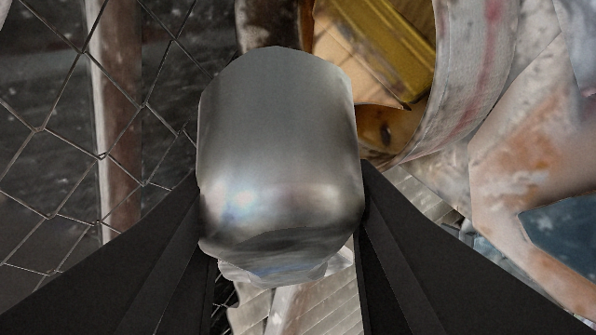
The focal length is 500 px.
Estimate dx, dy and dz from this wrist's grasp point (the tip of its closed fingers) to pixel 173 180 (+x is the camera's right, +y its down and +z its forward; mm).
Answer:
(-197, 17, 684)

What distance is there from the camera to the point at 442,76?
25.2cm

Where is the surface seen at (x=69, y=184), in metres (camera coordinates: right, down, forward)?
(-0.308, 0.023, 0.672)

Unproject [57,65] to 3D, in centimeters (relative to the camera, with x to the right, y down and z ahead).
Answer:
(-27.0, -11.5, 56.1)

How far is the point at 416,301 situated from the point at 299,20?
370 mm

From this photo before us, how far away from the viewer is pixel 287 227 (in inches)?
3.32

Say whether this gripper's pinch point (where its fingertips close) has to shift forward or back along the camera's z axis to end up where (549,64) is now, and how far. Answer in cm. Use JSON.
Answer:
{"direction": "forward", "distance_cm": 16.0}

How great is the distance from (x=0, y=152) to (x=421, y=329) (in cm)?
63.1

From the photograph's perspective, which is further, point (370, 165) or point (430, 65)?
point (430, 65)

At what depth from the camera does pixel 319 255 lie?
4.70 inches

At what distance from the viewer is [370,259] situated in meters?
0.106

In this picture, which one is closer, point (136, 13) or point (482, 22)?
point (482, 22)

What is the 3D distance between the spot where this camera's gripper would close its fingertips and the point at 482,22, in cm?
19.5

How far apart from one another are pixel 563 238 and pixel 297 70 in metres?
0.249

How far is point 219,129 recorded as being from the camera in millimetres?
95

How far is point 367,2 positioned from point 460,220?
113.6 cm

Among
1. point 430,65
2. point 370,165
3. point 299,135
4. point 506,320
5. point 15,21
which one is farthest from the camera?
point 15,21

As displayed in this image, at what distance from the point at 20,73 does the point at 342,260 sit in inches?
18.74

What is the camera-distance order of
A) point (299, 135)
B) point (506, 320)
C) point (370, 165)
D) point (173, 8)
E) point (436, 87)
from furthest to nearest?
1. point (173, 8)
2. point (436, 87)
3. point (370, 165)
4. point (299, 135)
5. point (506, 320)

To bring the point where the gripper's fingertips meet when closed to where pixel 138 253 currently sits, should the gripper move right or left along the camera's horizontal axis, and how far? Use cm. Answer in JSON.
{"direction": "left", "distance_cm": 2.0}

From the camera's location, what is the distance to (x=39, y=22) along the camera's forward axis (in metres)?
0.521

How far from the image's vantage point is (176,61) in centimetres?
66.7

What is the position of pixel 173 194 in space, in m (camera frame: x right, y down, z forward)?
(-0.023, 0.005, 0.094)

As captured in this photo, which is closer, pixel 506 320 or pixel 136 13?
pixel 506 320

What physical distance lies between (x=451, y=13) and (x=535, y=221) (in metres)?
0.134

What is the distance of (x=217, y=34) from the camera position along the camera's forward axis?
687 mm

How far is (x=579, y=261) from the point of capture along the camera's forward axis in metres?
0.278
